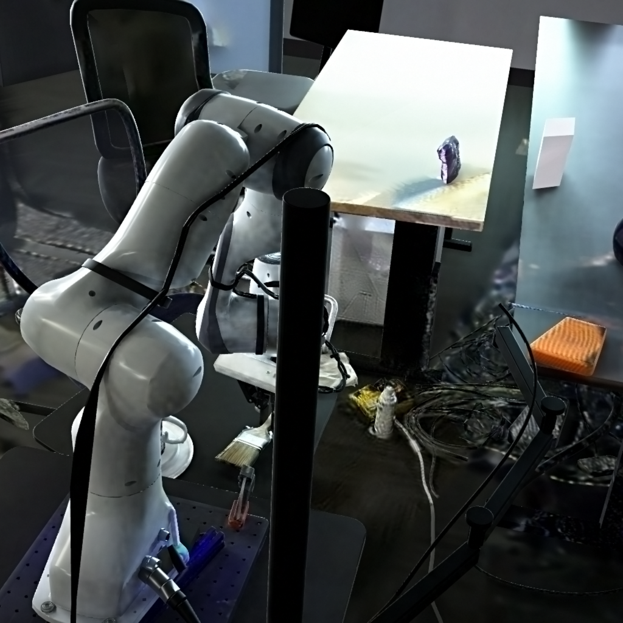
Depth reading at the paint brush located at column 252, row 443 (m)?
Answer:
1.77 m
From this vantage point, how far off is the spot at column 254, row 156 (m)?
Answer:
1.24 m
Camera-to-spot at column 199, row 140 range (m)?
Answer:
1.17 m
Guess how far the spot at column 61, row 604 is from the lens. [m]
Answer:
1.26 m
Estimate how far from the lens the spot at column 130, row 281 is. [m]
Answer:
1.16 m
